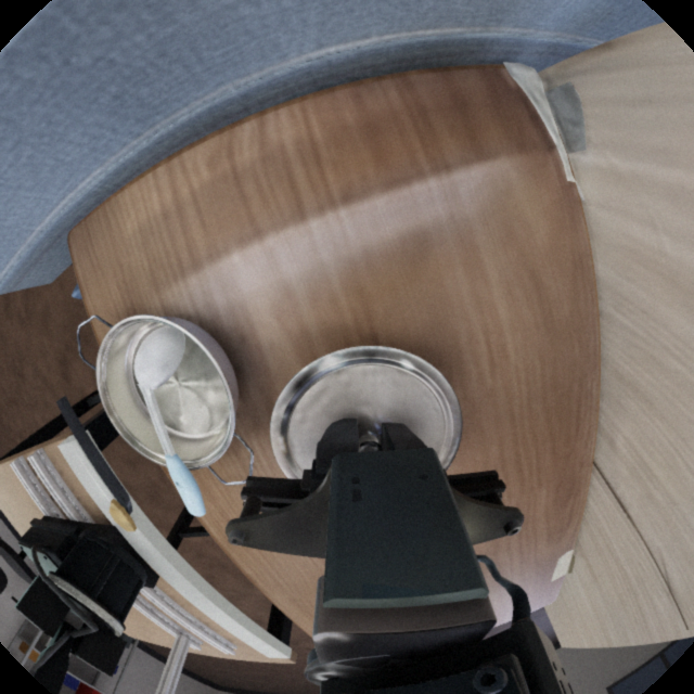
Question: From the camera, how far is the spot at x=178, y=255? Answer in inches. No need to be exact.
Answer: 6 in

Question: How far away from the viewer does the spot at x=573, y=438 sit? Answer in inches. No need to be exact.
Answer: 8 in

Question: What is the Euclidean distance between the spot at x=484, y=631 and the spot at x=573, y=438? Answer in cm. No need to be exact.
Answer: 23 cm

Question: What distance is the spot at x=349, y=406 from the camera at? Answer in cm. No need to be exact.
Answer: 15 cm

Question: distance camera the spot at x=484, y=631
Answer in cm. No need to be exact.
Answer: 3 cm

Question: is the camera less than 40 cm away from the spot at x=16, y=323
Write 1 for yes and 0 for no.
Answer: 0

